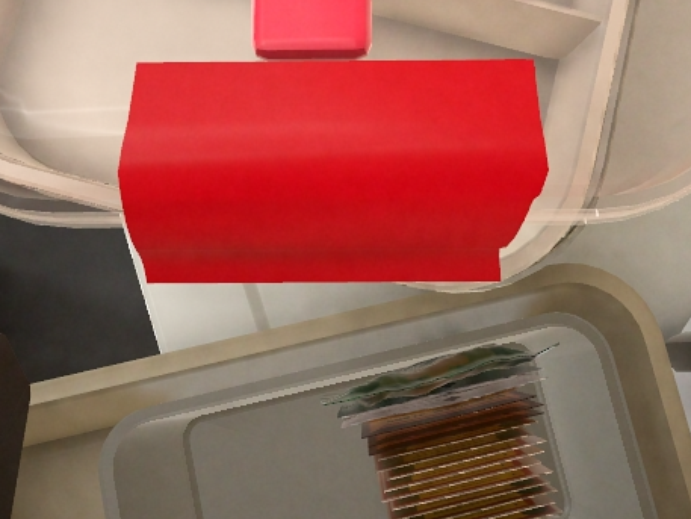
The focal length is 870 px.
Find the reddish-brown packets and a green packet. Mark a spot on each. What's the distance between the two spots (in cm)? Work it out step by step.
Reddish-brown packets: at (487, 403), depth ≈ 25.4 cm
Green packet: at (436, 366), depth ≈ 25.7 cm
Difference across the image ≈ 1.8 cm
Depth difference = 25.7 - 25.4 = 0.3 cm
Total distance = √(difference across the image² + depth difference²) = √(1.8² + 0.3²) = 1.8 cm
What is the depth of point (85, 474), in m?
0.32
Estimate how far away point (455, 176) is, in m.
0.14
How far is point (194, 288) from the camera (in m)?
0.33
